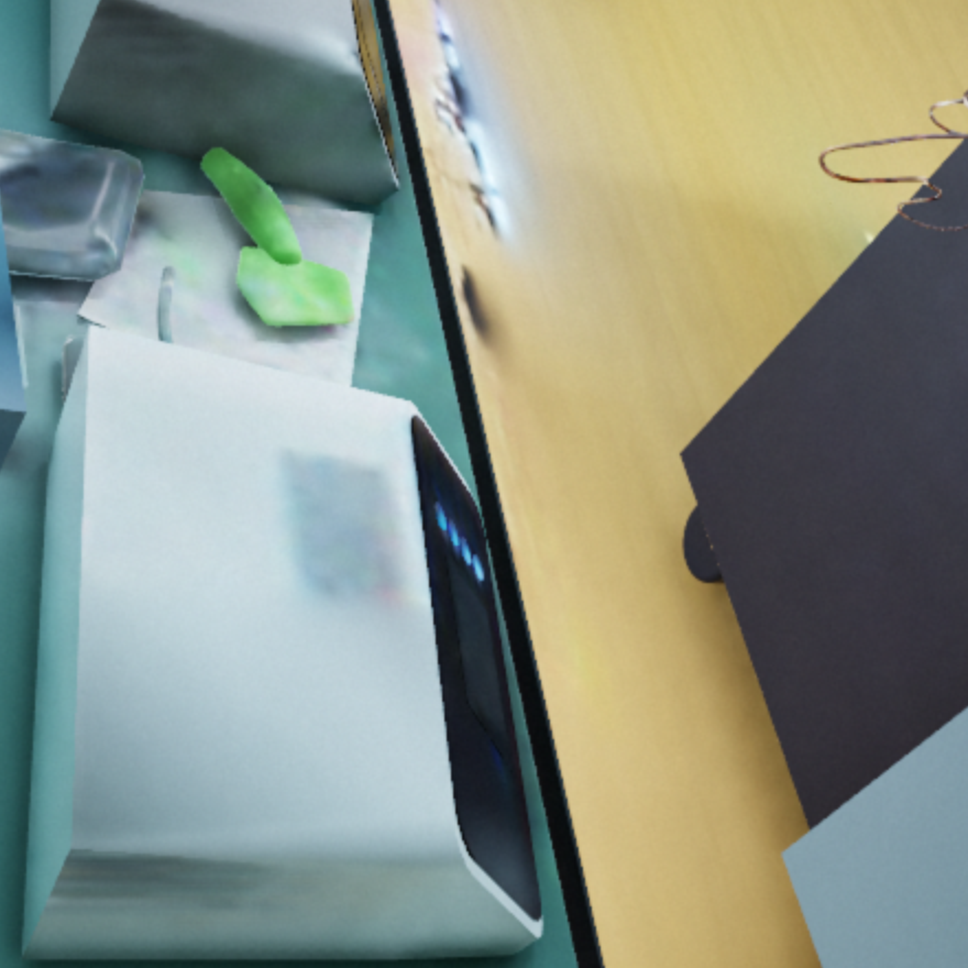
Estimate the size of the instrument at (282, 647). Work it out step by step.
True size ≈ 21.4 cm
Opposite edges: (282, 371), (282, 959)
Size in pixels = 959 - 371 = 588 px
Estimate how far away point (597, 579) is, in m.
1.911
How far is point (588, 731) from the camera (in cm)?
177.0
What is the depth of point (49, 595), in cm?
61.3
